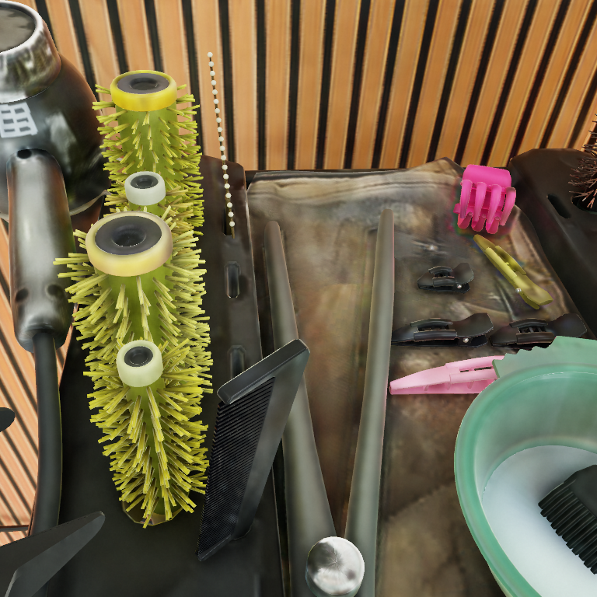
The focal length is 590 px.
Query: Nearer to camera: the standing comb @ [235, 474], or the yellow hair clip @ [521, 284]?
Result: the standing comb
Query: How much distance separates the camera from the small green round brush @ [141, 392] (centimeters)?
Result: 18.3 cm
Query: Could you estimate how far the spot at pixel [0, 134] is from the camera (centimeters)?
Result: 31.3 cm
